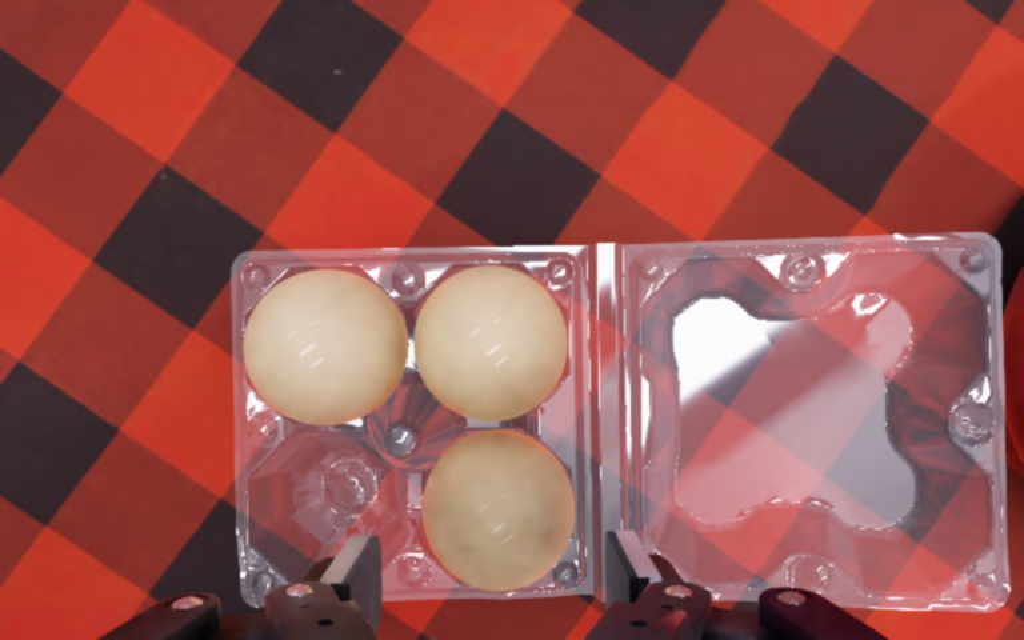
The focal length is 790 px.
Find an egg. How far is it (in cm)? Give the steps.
Position in the image: (500, 498)
Edge pixels: (498, 429), (498, 590)
Size in the image = 590 − 429 = 161 px
Real size ≈ 4.4 cm
Distance from the camera = focal length × real size ÷ size in the image = 790 × 4.4 ÷ 161 = 21.6 cm
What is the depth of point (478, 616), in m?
0.266
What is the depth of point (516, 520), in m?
0.199
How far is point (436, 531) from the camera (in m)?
0.210
